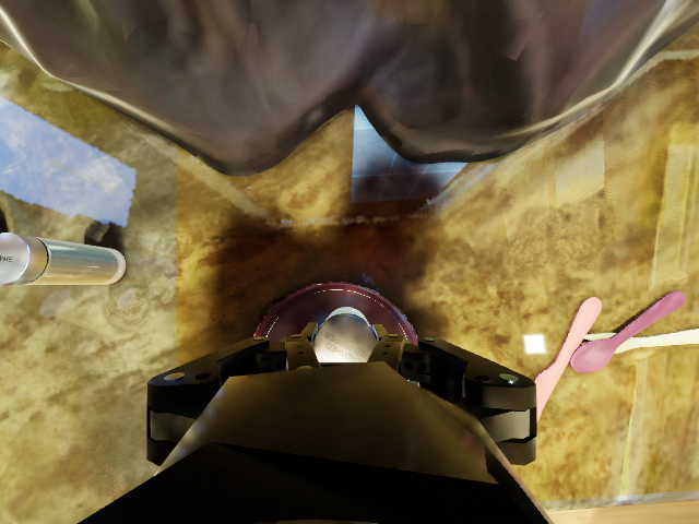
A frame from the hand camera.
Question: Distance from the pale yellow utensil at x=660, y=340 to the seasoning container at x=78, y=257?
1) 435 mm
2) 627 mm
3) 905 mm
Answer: 2

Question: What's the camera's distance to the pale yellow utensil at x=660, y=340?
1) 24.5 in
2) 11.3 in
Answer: 2

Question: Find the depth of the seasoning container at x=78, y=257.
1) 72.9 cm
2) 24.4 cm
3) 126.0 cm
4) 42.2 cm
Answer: 2

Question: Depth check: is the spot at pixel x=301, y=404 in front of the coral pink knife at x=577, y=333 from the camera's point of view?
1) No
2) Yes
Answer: 2

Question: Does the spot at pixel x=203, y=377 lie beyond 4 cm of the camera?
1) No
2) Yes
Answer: 2

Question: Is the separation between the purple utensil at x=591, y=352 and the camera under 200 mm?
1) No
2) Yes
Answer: 1

